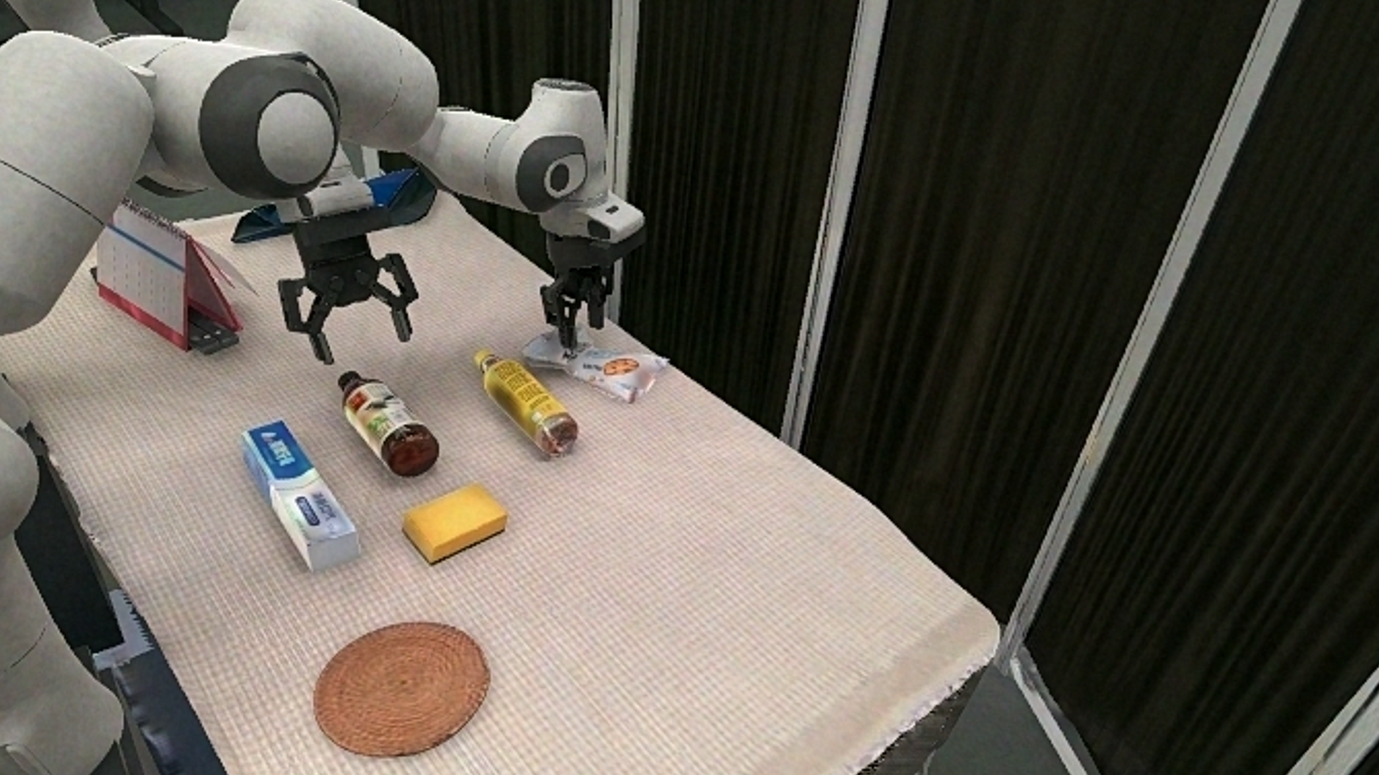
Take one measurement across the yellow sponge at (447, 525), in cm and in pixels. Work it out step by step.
Actual size: about 10.2 cm
Edges: (410, 542), (498, 503)
Apparent size = sqrt((498 - 410)^2 + (542 - 503)^2) = 96 px
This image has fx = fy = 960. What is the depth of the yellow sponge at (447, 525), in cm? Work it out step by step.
Depth = focal length * actual size / apparent size = 960 * 10.2 / 96 = 102.0 cm
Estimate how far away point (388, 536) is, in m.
1.066
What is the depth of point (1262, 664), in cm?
131.0
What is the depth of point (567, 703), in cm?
92.2
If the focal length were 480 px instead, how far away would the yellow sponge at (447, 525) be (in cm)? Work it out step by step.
Depth = focal length * actual size / apparent size = 480 * 10.2 / 96 = 51.0 cm
